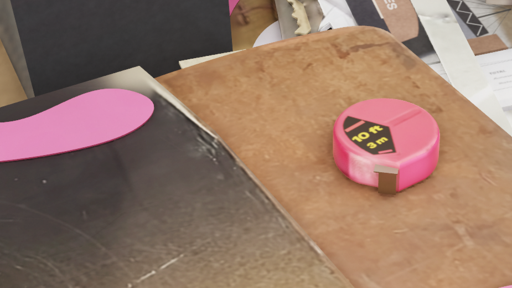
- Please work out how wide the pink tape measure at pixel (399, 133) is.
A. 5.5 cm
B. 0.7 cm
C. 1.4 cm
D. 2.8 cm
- A.
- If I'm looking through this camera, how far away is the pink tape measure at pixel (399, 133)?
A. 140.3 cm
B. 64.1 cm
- B.
